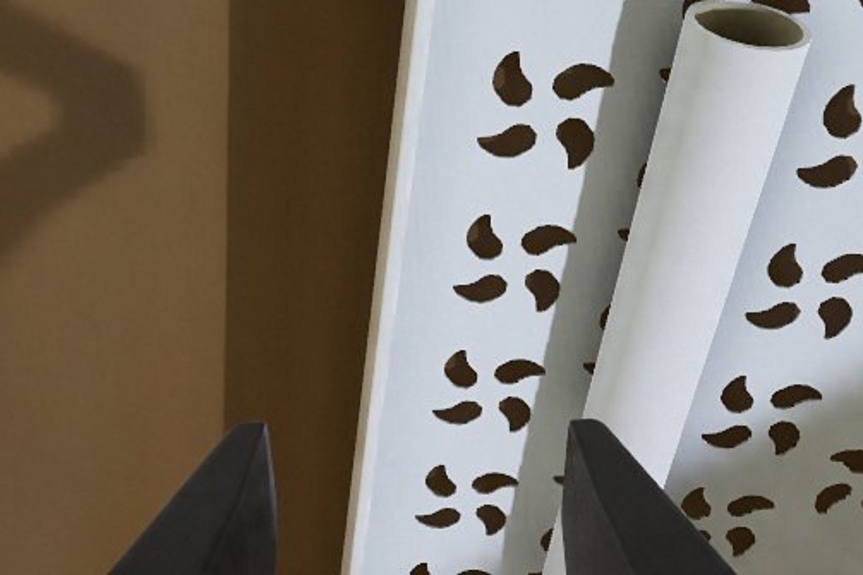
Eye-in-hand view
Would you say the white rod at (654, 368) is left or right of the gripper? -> right
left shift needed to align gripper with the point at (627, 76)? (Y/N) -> N
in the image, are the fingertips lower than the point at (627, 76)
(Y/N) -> Y
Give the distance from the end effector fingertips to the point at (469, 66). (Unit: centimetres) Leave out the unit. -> 7.5
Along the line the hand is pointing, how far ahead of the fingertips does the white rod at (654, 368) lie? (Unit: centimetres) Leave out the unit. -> 5.8
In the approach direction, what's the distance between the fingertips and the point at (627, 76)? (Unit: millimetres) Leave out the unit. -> 74
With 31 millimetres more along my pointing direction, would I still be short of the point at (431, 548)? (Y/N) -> Y
